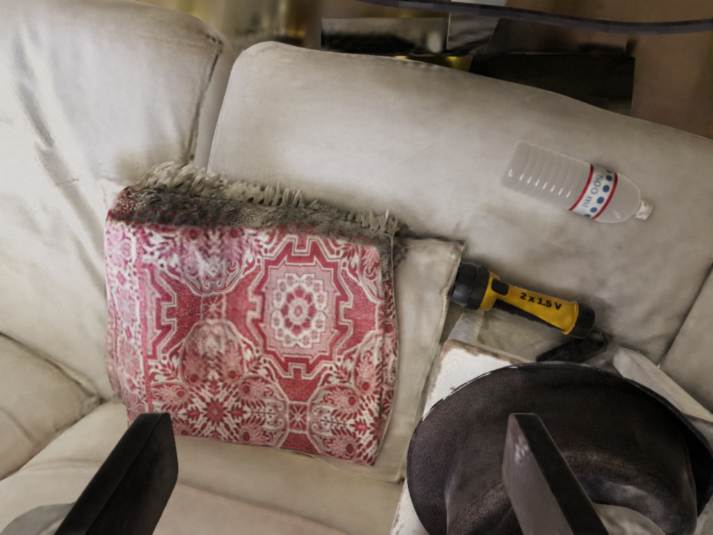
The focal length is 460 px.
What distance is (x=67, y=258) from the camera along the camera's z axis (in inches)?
31.24

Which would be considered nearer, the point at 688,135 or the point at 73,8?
the point at 688,135

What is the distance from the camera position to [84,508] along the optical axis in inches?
3.45

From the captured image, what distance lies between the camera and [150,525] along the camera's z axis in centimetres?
10.6

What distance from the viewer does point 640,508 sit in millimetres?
364

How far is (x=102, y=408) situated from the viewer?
845 mm

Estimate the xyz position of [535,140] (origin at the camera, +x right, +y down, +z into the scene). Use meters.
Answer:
(0.237, -0.168, 0.612)

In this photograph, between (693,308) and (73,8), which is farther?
(73,8)

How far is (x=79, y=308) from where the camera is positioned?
81.5 cm

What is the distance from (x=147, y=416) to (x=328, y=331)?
1.747 feet

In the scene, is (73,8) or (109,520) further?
(73,8)

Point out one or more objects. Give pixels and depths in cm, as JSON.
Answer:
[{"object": "red patterned folded cloth", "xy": [319, 299], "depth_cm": 63.6}, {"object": "clear plastic bottle", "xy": [551, 181], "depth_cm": 58.9}, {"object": "small white chair", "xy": [450, 366], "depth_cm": 47.3}, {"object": "pillow", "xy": [431, 262], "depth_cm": 65.9}]

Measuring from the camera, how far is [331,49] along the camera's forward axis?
1.000 metres

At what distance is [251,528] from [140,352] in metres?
0.284

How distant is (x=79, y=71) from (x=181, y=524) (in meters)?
0.692

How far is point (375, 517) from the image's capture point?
0.712 m

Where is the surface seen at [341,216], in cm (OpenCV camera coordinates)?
(-2.2, -7.4, 66.8)

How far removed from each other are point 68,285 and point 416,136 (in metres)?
0.646
